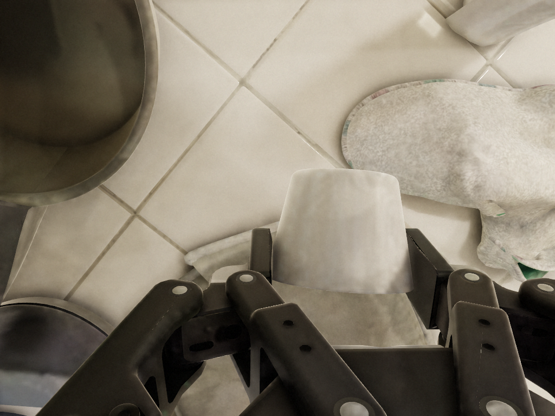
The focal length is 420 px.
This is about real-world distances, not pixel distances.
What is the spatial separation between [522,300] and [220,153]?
198 millimetres

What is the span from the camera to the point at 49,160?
10.11 inches

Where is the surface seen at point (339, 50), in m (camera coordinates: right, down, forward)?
(0.039, -0.099, 0.266)

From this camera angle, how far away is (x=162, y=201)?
0.918ft

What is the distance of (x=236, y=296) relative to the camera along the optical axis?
114 millimetres

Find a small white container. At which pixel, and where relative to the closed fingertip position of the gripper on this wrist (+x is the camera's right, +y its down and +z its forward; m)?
(363, 222), offset (0.006, -0.011, -0.033)

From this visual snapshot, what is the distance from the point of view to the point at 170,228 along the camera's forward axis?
0.283 m

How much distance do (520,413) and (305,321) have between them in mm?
43

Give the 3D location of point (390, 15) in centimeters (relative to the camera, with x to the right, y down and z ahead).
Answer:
(7.0, -12.0, 26.3)

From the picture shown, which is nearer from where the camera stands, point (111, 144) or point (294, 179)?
point (294, 179)

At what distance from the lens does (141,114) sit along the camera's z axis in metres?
0.203

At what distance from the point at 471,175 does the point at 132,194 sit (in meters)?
0.208

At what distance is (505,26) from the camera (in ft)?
0.759

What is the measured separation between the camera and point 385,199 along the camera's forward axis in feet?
0.474

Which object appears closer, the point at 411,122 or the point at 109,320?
the point at 411,122

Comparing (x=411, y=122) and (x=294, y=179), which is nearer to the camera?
(x=294, y=179)

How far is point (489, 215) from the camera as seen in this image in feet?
0.859

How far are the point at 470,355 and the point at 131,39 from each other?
0.774ft
